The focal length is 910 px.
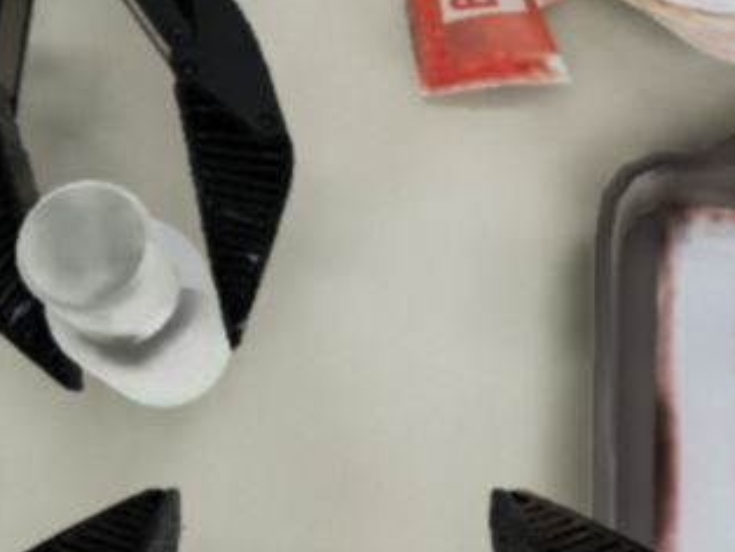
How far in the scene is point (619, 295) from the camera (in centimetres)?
30.2

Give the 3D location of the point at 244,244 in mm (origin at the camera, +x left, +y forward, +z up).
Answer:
(32, 229, 8)

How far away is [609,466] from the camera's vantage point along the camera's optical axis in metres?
0.27

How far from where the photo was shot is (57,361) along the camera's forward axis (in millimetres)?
228

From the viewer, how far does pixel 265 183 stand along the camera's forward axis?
0.753 feet

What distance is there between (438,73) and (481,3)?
0.097 ft

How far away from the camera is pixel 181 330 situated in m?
0.21

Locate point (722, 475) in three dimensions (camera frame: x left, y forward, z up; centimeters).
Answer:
(-10.7, 28.8, -6.0)

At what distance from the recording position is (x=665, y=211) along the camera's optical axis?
1.014 ft

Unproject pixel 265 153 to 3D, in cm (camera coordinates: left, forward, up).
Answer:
(2.6, 23.0, 3.2)

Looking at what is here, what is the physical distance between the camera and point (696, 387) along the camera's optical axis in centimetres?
29.4

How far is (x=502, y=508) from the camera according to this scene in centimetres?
16.1

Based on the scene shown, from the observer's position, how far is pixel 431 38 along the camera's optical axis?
31.9 cm
